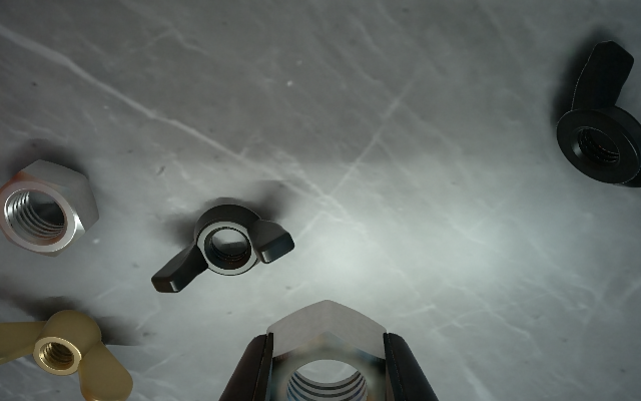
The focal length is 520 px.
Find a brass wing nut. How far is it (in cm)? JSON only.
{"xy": [46, 341], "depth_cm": 15.8}
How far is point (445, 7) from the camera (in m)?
0.128
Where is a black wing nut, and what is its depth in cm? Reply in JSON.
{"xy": [573, 132], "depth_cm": 13.2}
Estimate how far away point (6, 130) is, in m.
0.144
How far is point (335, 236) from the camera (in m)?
0.154
